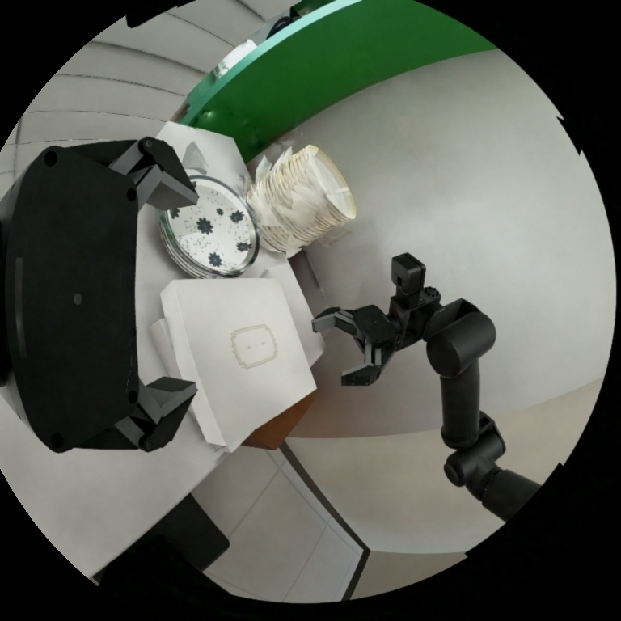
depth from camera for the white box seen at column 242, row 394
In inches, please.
10.4 in
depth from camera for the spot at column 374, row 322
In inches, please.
14.2 in
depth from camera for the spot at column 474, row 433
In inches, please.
13.2 in
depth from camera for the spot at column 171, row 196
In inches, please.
4.1 in
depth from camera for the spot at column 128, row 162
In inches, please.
2.6 in
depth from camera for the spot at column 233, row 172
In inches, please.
19.9 in
